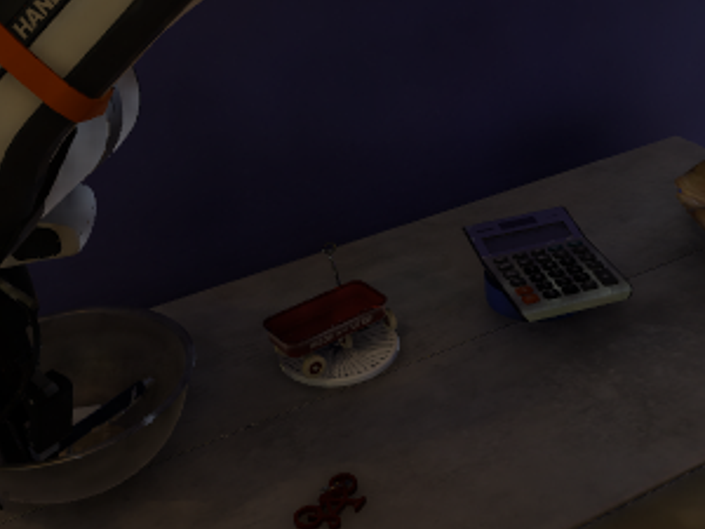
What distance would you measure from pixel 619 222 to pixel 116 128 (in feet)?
1.959

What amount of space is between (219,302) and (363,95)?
250 millimetres

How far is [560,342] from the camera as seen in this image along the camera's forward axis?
0.826 meters

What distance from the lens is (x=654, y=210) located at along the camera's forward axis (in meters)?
1.011

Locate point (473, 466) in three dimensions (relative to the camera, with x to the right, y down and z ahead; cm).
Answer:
(8.7, 14.5, 70.4)

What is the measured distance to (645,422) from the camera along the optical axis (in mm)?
726

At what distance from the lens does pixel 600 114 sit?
115.1 cm

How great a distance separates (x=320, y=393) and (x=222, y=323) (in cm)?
15.3

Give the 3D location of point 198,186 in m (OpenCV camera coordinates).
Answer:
(-0.145, -0.073, 0.939)

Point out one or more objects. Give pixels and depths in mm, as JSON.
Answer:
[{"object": "calculator", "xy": [539, 245], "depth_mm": 890}, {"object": "red toy wagon", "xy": [309, 325], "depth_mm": 828}]

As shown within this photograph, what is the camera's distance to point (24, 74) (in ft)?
1.412

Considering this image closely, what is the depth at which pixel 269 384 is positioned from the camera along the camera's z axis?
81.8cm

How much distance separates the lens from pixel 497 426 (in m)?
0.739

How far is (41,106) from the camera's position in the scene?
44.0cm

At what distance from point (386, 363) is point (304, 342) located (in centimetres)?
7.6
